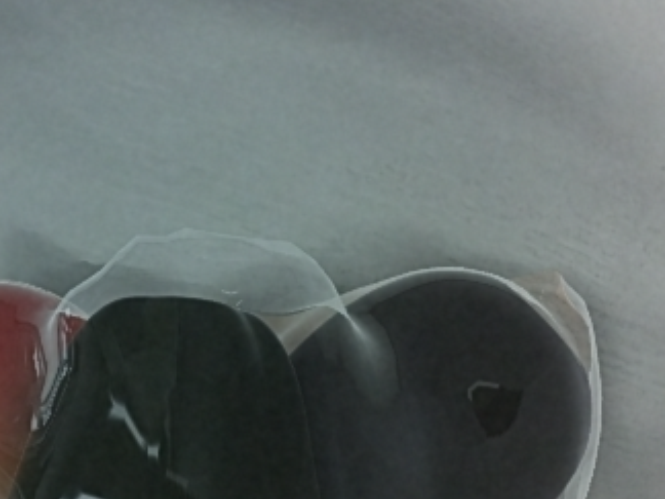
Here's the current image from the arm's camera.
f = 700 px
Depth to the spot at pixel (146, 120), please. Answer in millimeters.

Around 216mm

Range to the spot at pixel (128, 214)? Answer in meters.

Around 0.213m

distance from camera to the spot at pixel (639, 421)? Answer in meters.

Around 0.229m

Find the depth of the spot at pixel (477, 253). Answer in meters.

Around 0.225m

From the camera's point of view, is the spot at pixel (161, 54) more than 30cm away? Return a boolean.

False

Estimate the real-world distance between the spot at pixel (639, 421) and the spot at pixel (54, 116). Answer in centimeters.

Around 22.7cm

